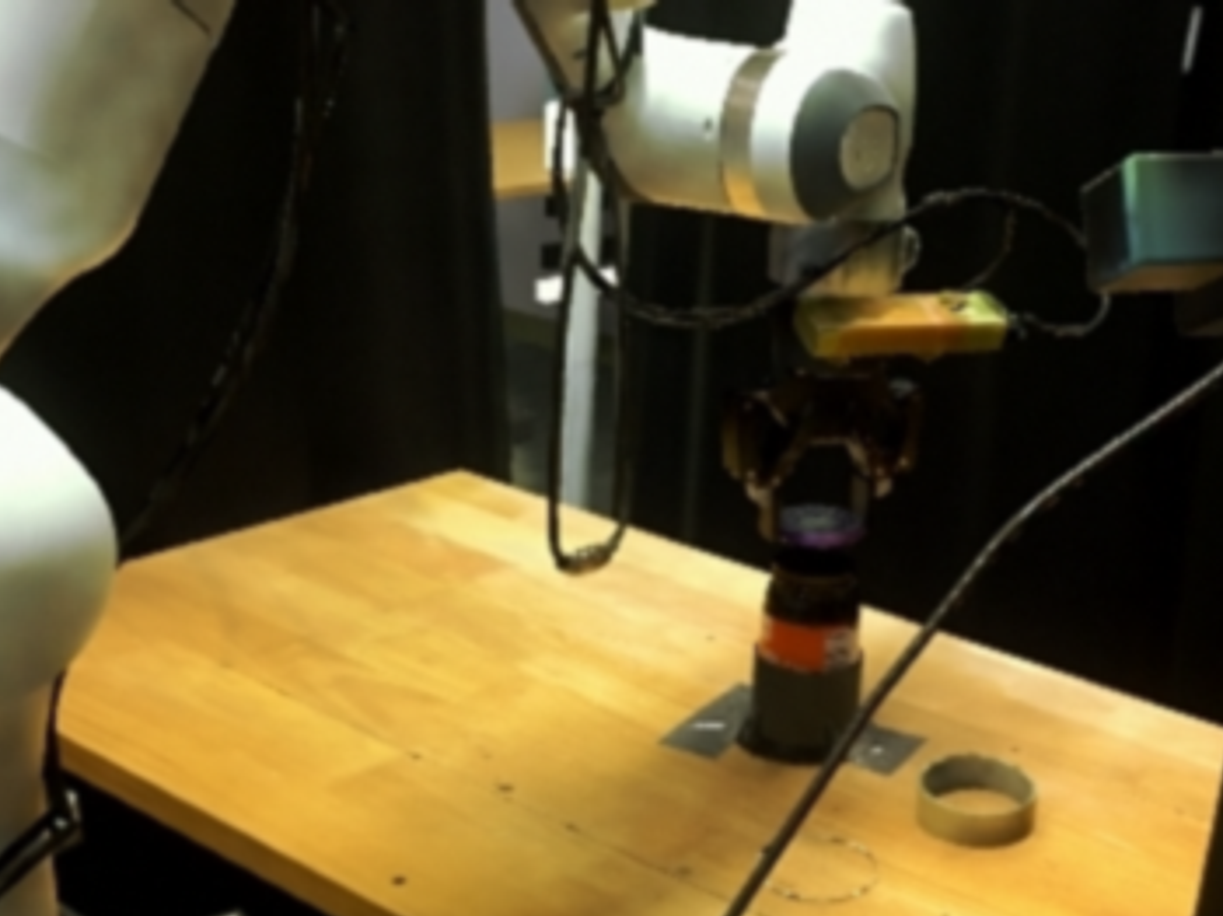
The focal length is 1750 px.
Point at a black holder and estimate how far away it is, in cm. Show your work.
Position in the image: (812, 711)
Edges: (796, 765), (799, 671)
Span in pixels = sqrt((799 - 796)^2 + (765 - 671)^2) = 94 px
Physical span: about 6.8 cm
Distance = focal length * physical span / span in pixels = 1750 * 6.8 / 94 = 126.6 cm
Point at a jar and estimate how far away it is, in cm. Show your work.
Position in the image: (822, 627)
Edges: (761, 610), (858, 610)
Span in pixels = 858 - 761 = 97 px
Physical span: about 6.8 cm
Distance = focal length * physical span / span in pixels = 1750 * 6.8 / 97 = 122.7 cm
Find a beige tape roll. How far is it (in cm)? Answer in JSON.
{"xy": [941, 770], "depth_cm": 121.0}
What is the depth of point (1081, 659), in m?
1.665
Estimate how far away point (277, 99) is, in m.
1.522
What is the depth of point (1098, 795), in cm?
123.7
